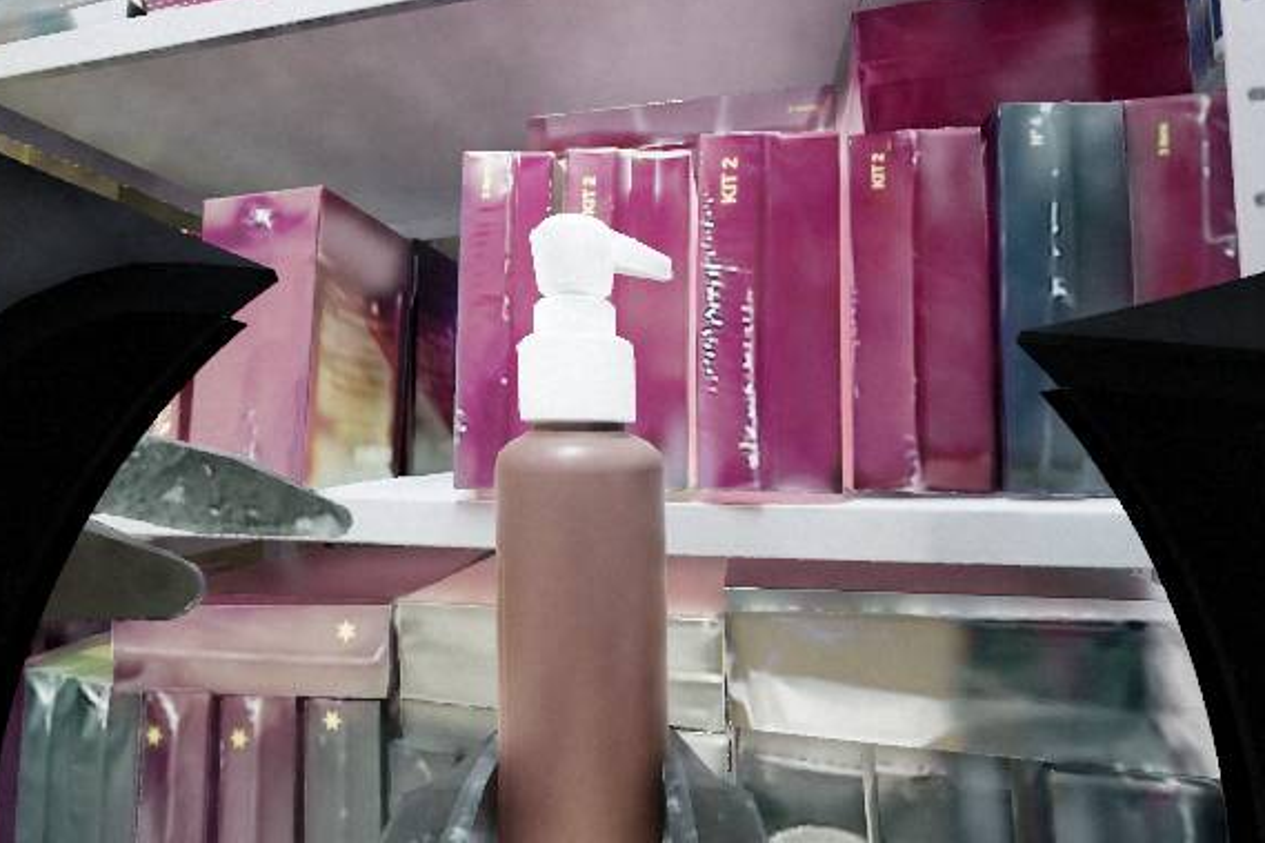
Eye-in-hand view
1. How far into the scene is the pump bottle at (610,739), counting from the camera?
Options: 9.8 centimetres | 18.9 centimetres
9.8 centimetres
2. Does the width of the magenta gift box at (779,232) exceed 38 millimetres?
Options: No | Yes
Yes
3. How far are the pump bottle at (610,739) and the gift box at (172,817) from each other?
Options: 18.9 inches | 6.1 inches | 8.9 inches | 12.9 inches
18.9 inches
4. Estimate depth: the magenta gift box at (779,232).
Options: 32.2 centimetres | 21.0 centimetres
32.2 centimetres
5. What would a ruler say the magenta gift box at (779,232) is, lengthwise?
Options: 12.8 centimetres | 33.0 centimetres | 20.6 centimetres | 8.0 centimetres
20.6 centimetres
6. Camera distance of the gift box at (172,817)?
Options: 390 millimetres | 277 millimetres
390 millimetres
